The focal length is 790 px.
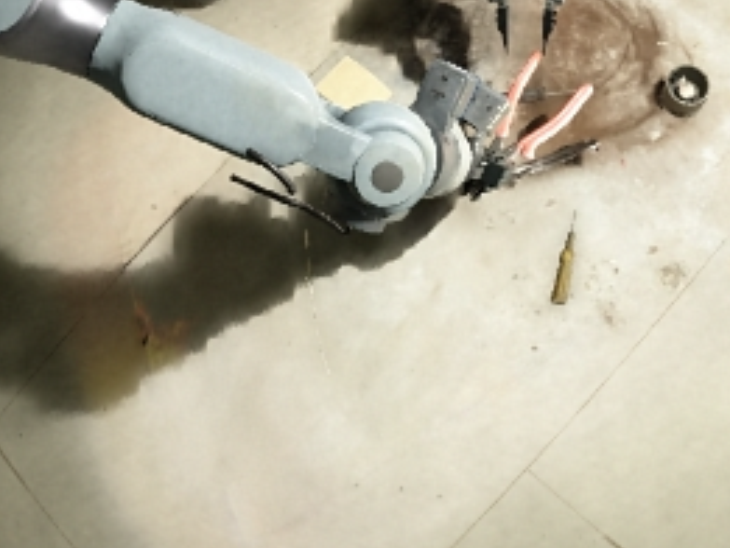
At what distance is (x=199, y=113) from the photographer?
1.887 ft

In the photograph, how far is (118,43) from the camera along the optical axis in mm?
555

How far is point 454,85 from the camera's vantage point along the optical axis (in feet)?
2.227

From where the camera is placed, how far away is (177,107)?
571 mm

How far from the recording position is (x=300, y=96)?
0.582m

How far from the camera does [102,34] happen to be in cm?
55.4

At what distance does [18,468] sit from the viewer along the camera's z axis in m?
1.118

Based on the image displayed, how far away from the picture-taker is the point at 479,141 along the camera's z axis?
0.771 meters

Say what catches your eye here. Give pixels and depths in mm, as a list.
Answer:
- red handled pliers (513,152): 911 mm
